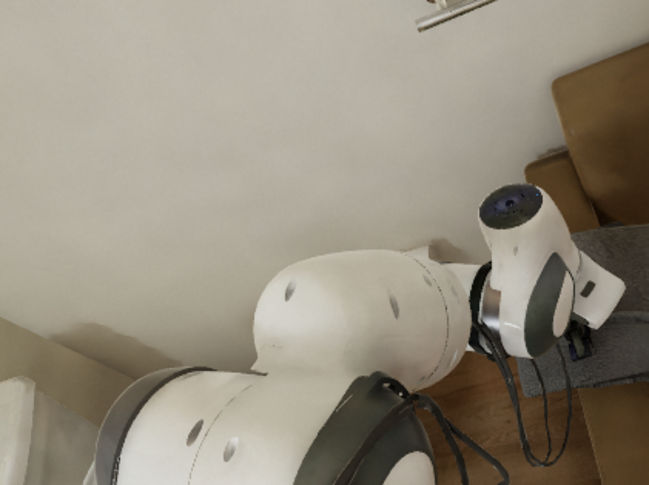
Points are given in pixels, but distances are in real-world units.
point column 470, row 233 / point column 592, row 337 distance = 0.64 m
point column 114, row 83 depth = 1.16 m
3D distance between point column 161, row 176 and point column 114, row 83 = 0.23 m
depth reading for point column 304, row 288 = 0.43 m
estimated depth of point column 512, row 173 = 1.37 m
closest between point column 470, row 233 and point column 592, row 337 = point column 592, row 337
